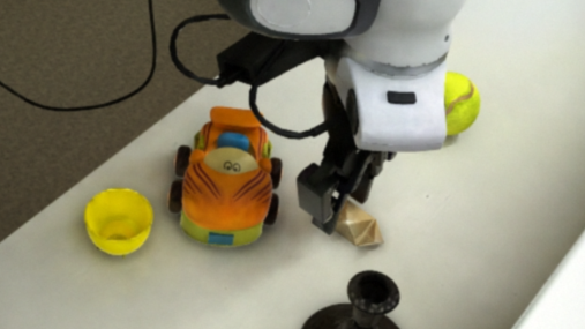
Between the orange toy car seen at 230,179 and pixel 97,0, how much farther out is the latter? Tell me briefly. -> 151 cm behind.
Does pixel 257,15 or pixel 242,178 sit farther from the camera? Answer in a sentence. -> Pixel 242,178 is the farther one.
Along the viewing direction, how far away is pixel 340,107? Tell me briefly. -> Looks like 76 cm.
Give an estimate of the distance between pixel 113,81 and the orange toy car seen at 230,179. Tell me briefly. -> Estimated: 140 cm.
